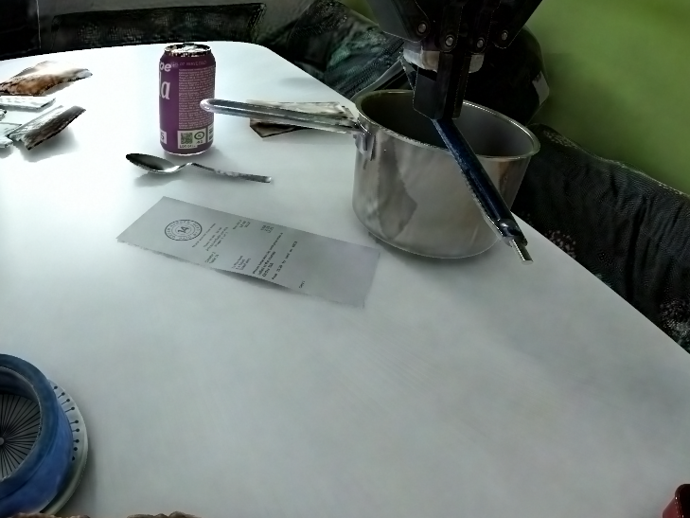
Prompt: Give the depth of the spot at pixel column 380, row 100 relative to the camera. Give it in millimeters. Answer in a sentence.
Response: The depth is 435 mm.

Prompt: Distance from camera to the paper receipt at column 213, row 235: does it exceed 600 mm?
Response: No.

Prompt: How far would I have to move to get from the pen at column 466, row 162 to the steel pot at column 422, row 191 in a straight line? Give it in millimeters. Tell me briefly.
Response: About 128 mm.

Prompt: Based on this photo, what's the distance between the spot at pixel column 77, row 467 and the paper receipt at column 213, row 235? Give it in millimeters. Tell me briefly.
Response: About 230 mm.

